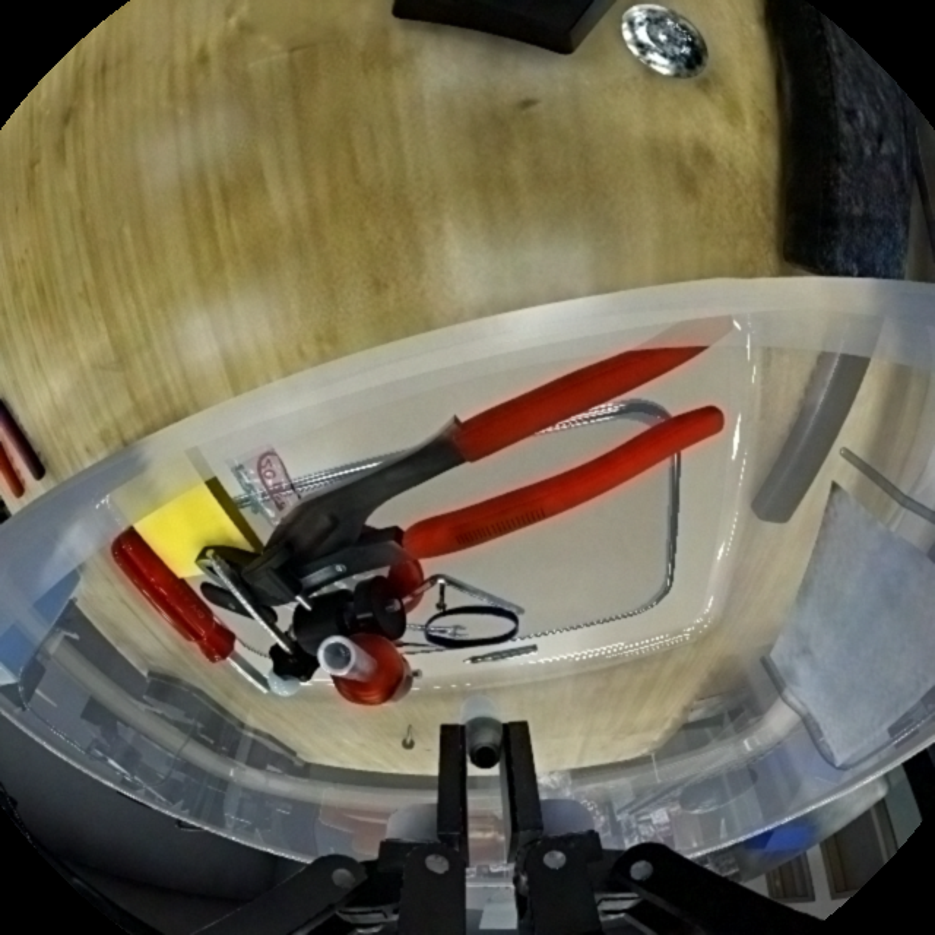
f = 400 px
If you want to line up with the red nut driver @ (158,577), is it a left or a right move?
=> Left.
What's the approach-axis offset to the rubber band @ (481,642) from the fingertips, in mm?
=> About 103mm.
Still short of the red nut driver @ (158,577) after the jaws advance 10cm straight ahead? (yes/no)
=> No.
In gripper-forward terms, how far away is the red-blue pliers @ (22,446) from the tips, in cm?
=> About 6cm.
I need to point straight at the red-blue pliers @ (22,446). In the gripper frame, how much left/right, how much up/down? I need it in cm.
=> 29cm left, 8cm up.
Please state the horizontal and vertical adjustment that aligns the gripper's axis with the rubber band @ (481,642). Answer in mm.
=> 3mm right, 35mm down.
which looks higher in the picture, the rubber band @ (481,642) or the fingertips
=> The rubber band @ (481,642).
